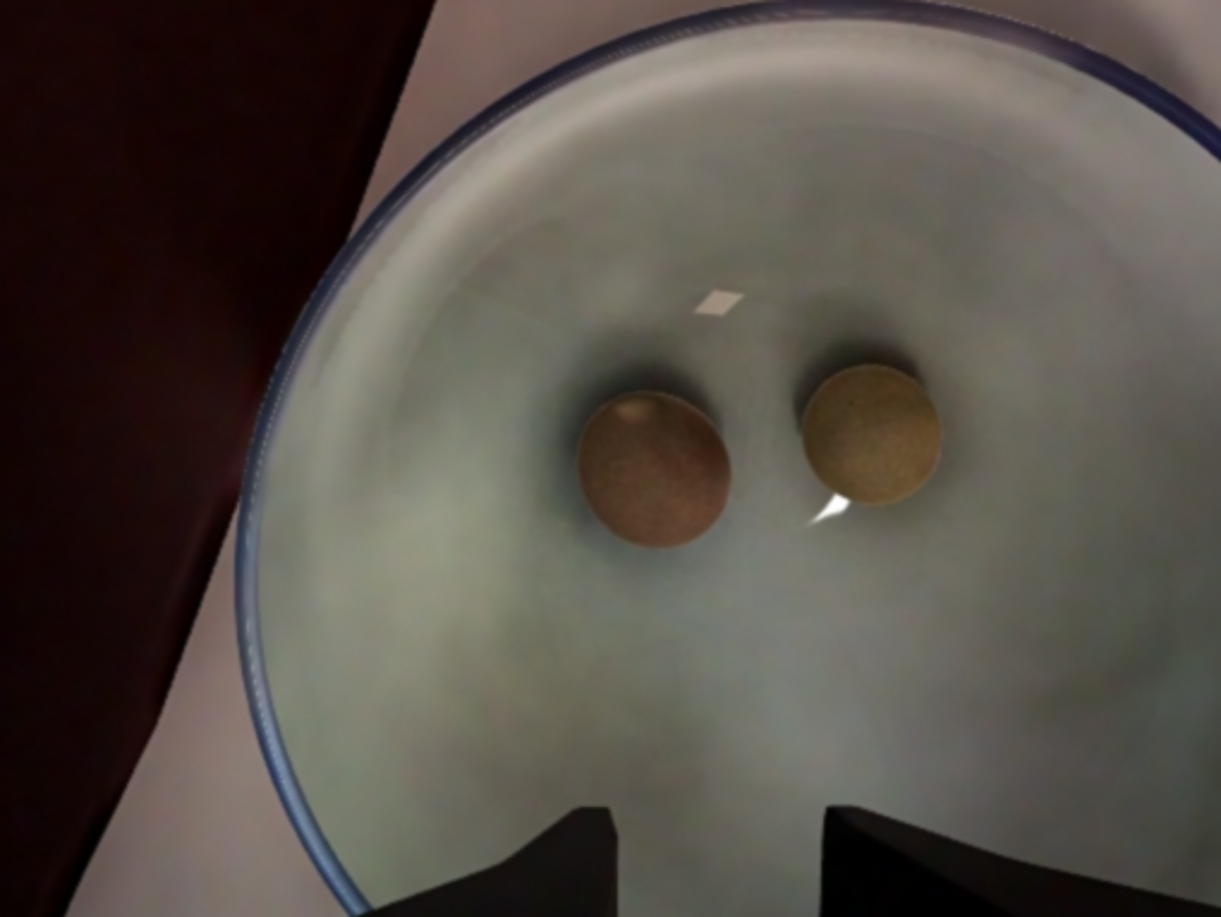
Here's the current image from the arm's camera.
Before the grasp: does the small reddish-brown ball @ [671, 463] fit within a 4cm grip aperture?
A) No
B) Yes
B
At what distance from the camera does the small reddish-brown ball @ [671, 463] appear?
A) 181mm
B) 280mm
B
